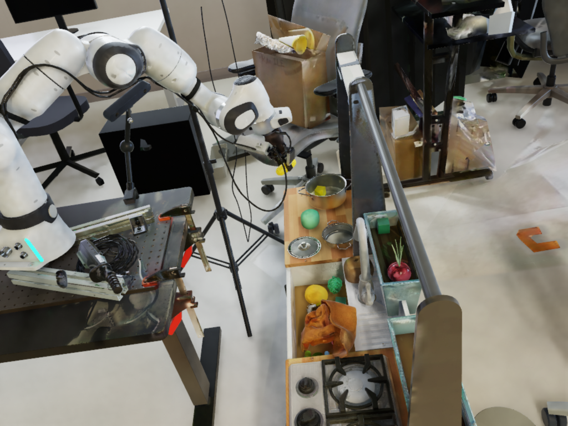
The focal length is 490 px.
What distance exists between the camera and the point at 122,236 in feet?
4.356

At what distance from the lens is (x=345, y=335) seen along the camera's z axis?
106.6 centimetres

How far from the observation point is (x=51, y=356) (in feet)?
6.631

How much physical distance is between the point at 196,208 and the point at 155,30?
1632 millimetres

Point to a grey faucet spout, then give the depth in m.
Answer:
(365, 274), 1.183 m

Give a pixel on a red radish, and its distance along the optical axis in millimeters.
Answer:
(402, 273), 1072 millimeters

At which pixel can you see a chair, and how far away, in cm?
(556, 34), 254.6 cm

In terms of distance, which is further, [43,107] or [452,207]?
[452,207]

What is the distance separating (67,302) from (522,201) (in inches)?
82.04

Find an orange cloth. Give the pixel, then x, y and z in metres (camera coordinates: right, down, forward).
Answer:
(342, 317), at (0.138, 0.246, 1.148)

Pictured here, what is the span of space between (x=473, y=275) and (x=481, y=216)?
1.367 feet

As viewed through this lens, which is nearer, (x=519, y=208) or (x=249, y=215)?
(x=519, y=208)

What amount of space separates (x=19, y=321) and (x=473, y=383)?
139.8cm

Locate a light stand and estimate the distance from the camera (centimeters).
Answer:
(223,214), 195.8 centimeters

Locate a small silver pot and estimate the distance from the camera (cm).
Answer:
[335,232], 148.0 cm

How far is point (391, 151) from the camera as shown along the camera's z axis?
268.0 centimetres

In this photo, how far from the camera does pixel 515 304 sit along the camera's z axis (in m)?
1.875

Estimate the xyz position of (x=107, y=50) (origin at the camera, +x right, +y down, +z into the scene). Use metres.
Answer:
(-0.393, -0.361, 1.081)

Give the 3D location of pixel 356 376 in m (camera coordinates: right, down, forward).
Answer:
(0.156, 0.352, 1.044)

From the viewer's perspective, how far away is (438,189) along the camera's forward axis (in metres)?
2.551

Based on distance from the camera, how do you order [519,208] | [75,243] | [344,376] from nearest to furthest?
[344,376] < [75,243] < [519,208]

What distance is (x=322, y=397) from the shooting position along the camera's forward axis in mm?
1026

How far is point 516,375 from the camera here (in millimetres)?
1638
